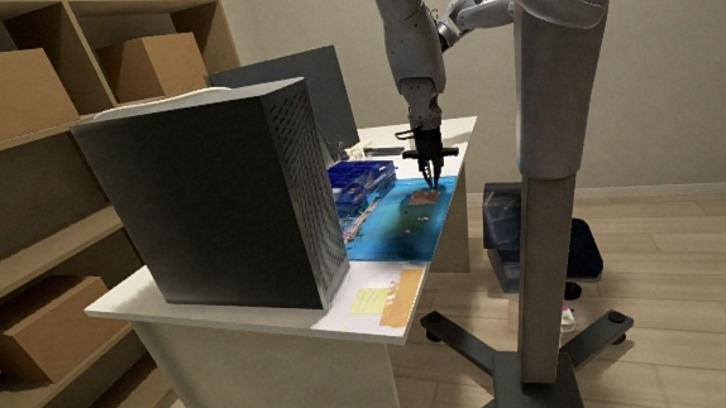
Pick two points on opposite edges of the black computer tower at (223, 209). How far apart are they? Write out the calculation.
Real size ≈ 38.2 cm
Opposite edges: (127, 233), (331, 184)
Size in pixels = √((331 − 127)² + (233 − 184)²) = 210 px
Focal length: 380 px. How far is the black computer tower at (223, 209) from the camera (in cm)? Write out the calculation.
Depth = focal length × real size ÷ size in pixels = 380 × 38.2 ÷ 210 = 69.1 cm
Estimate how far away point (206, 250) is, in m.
0.674
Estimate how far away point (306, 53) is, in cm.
127.5
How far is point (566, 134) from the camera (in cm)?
76.9
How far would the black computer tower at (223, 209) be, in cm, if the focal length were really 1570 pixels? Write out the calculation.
Depth = focal length × real size ÷ size in pixels = 1570 × 38.2 ÷ 210 = 285.6 cm
